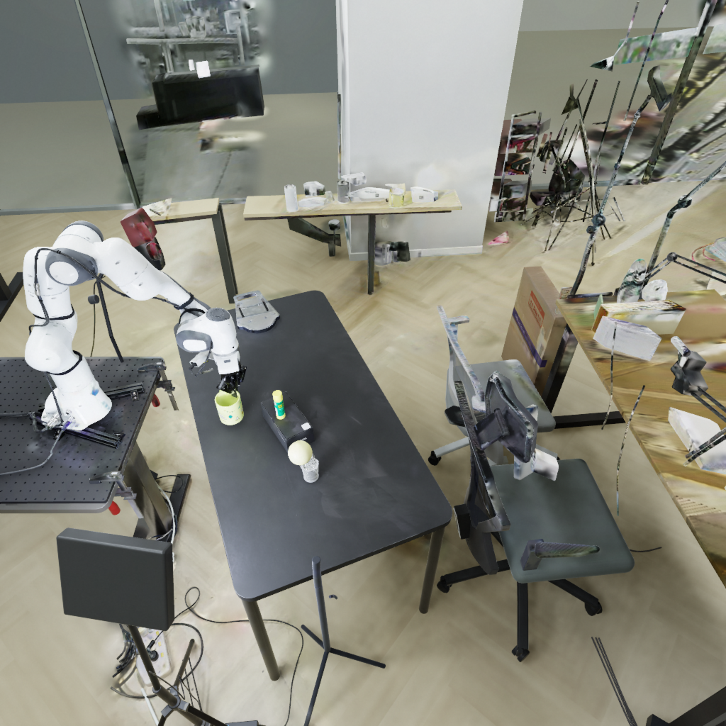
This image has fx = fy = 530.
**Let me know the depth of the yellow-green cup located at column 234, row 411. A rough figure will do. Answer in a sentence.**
Seen from the camera, the yellow-green cup located at column 234, row 411 lies at a depth of 1.8 meters.

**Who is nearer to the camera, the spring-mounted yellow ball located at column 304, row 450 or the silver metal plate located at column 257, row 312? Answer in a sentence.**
Comparing the spring-mounted yellow ball located at column 304, row 450 and the silver metal plate located at column 257, row 312, the smaller distance from the camera belongs to the spring-mounted yellow ball.

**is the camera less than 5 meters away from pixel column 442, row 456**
yes

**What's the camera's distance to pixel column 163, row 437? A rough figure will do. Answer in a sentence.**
Judging by eye, pixel column 163, row 437 is 2.8 meters from the camera.

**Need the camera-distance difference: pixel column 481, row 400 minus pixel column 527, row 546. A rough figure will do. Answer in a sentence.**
The distance from the camera to pixel column 481, row 400 exceeds that to pixel column 527, row 546 by 0.4 meters.

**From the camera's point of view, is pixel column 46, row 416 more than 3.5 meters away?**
no

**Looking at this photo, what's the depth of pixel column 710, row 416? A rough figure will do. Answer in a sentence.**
Along the camera's viewing axis, pixel column 710, row 416 is 1.9 meters out.

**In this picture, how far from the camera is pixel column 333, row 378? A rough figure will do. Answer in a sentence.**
The distance between the lens and pixel column 333, row 378 is 2.1 meters.

